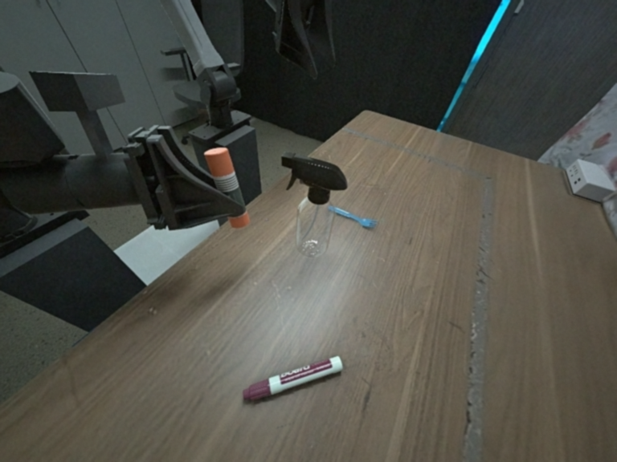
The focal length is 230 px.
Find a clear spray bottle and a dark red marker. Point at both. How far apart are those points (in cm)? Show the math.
Clear spray bottle: at (319, 228), depth ≈ 33.5 cm
Dark red marker: at (324, 366), depth ≈ 28.3 cm
Offset across the image ≈ 17.5 cm
Depth offset = 33.5 - 28.3 = 5.2 cm
Distance = sqrt(offset across the image^2 + depth offset^2) = sqrt(17.5^2 + 5.2^2) = 18.3 cm
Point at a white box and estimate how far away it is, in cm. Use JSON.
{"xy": [584, 187], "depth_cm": 58.8}
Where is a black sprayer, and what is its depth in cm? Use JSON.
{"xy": [316, 172], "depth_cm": 28.6}
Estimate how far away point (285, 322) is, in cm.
33.2
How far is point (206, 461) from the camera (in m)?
0.23
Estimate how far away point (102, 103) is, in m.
0.20
